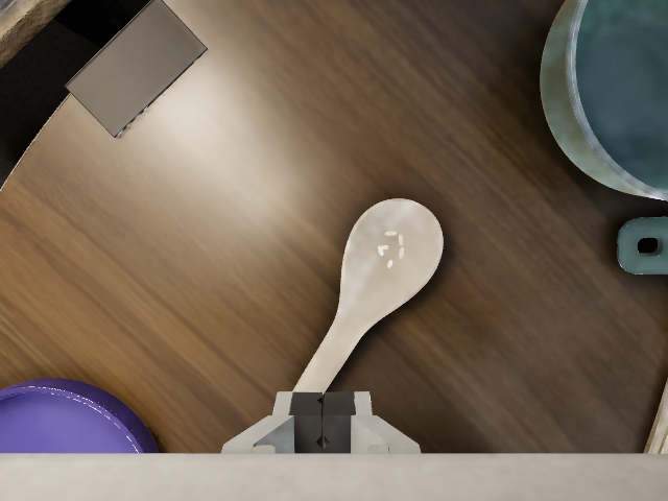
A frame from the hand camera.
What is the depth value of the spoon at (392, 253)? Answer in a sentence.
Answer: The distance from the camera to the spoon at (392, 253) comes out to 225 millimetres.
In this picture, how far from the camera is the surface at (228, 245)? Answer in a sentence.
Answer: Looking through the camera, the surface at (228, 245) is about 226 millimetres away.
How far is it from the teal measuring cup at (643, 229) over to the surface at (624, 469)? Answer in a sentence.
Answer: The teal measuring cup at (643, 229) and the surface at (624, 469) sit about 126 millimetres from each other.
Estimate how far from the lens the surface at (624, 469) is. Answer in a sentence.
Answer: From where the picture was taken, the surface at (624, 469) is about 119 millimetres away.
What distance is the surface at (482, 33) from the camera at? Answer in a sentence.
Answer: The depth of the surface at (482, 33) is 216 millimetres.
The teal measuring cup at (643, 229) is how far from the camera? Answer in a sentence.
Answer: From where the picture was taken, the teal measuring cup at (643, 229) is about 215 millimetres away.
